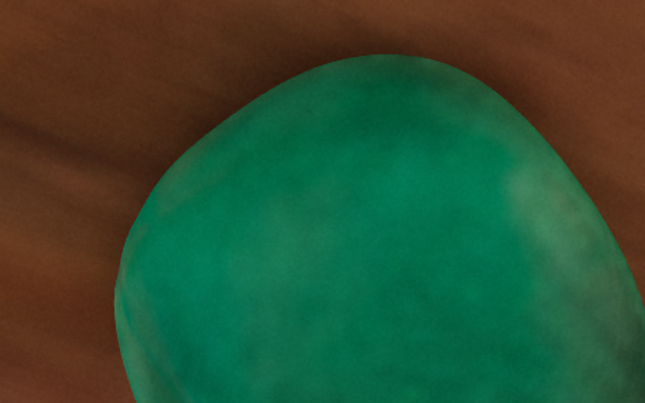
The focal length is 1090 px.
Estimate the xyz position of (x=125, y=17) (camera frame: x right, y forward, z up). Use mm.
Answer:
(-28, 151, 26)

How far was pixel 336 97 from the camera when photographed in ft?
0.403

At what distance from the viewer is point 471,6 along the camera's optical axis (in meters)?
0.151

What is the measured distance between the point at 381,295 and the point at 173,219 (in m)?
0.031

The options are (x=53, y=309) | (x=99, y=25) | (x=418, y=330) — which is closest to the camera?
(x=418, y=330)

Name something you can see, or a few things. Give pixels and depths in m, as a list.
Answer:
- green ball [299, 360]: 0.106 m

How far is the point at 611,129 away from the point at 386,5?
3.9cm

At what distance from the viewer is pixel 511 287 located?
108 mm

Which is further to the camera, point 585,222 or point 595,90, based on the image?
point 595,90

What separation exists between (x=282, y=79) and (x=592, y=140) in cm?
4.7

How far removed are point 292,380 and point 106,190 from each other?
68 mm

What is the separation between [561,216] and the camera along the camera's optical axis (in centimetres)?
11.2

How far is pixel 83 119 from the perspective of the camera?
0.520 ft

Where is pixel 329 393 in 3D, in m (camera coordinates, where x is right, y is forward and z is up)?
(0.001, 0.106, -0.019)

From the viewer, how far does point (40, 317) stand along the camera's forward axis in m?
0.175

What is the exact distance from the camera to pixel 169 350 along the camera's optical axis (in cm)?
12.4

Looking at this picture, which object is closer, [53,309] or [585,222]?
[585,222]

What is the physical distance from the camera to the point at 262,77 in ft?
0.511
